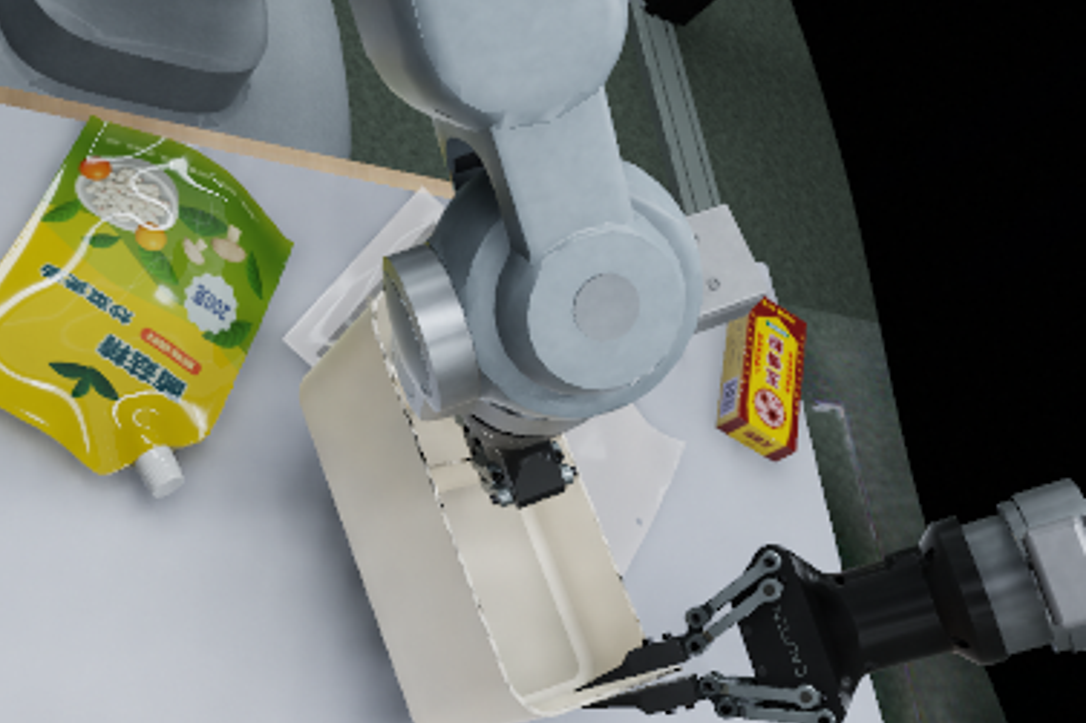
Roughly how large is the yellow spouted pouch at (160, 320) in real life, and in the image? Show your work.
Real size: about 14.5 cm
Edge pixels: (20, 230), (238, 370)
Size in the image = sqrt((238 - 20)^2 + (370 - 230)^2) = 259 px
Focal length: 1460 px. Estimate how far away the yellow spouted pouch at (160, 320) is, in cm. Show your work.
Distance = focal length * real size / size in the image = 1460 * 14.5 / 259 = 81.7 cm
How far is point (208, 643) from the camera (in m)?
0.782
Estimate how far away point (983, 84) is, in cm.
219.2
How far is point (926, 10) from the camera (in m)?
2.293
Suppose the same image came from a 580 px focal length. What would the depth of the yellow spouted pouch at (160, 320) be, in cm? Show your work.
Distance = focal length * real size / size in the image = 580 * 14.5 / 259 = 32.5 cm
